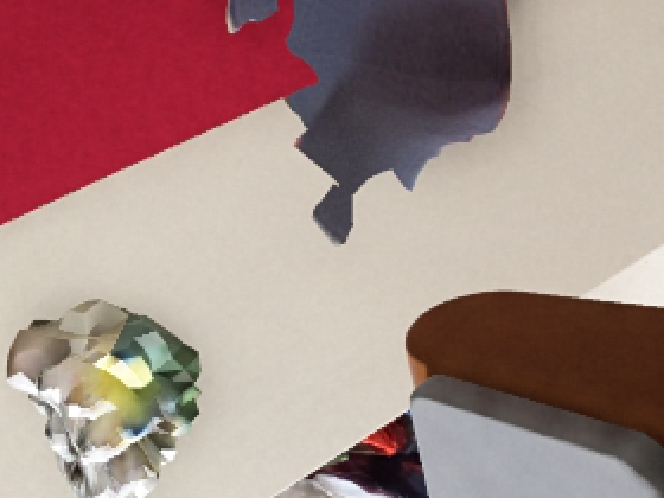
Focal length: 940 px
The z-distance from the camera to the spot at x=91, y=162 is 22.0 cm.
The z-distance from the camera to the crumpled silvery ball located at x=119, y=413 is 23.3 cm.
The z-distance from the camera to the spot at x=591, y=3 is 18.8 cm.
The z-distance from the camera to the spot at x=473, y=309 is 9.9 cm.
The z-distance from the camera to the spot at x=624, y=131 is 20.0 cm.
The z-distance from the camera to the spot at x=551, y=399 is 8.2 cm.
